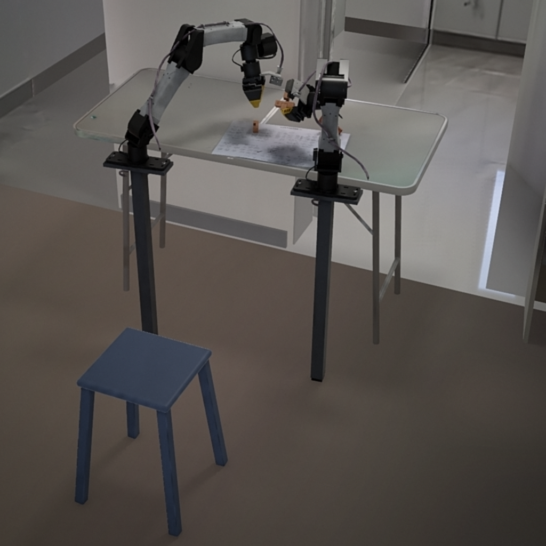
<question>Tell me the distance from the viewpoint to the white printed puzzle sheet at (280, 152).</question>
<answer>approx. 3.33 metres</answer>
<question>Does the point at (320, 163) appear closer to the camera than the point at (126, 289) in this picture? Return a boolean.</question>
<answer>true</answer>
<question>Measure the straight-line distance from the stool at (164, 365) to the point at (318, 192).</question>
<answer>approx. 0.71 metres</answer>
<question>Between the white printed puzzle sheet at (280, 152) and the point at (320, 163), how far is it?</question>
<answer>approx. 0.32 metres</answer>
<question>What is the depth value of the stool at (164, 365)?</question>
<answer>approx. 2.82 metres</answer>
